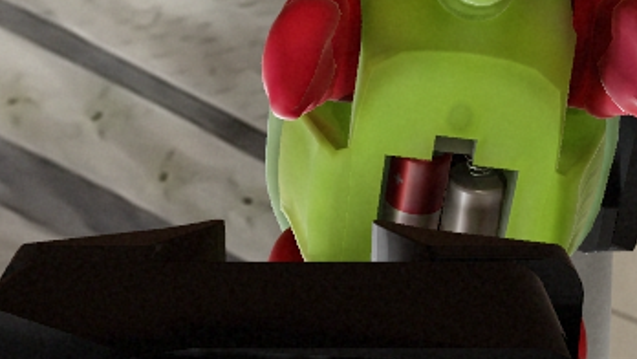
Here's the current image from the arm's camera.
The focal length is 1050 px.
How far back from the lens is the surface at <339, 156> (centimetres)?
I'd estimate 24.0 cm.
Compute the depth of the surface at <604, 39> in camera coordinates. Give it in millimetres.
232 mm or so.
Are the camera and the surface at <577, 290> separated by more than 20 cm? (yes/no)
No
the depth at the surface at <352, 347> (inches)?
The camera is 4.7 in from the surface at <352, 347>.
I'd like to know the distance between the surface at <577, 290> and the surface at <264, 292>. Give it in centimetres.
They're about 4.1 cm apart.
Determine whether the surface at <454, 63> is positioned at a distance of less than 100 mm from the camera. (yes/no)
No
